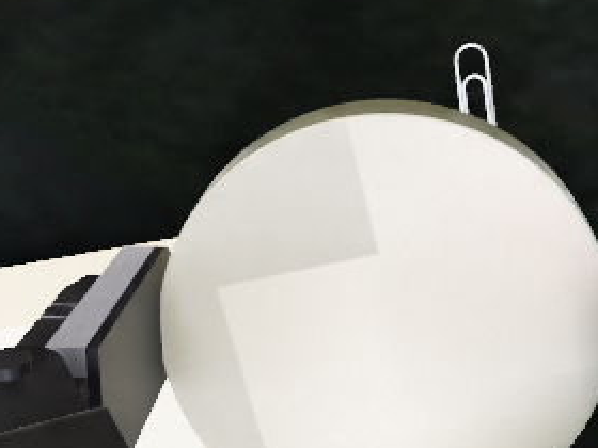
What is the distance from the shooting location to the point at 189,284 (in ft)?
0.475

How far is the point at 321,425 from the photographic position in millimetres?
151

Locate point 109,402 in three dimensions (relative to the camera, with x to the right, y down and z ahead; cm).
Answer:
(-2.4, 2.3, 12.3)

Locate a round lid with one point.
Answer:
(376, 355)

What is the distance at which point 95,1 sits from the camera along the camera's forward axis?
0.667ft

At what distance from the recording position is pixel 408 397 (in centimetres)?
14.8

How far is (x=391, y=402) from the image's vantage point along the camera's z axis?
0.149 m

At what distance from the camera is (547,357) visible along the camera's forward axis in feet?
0.469

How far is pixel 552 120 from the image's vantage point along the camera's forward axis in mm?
202

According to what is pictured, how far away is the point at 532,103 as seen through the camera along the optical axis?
0.201 metres

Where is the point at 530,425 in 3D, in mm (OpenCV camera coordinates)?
(38, 33, 148)
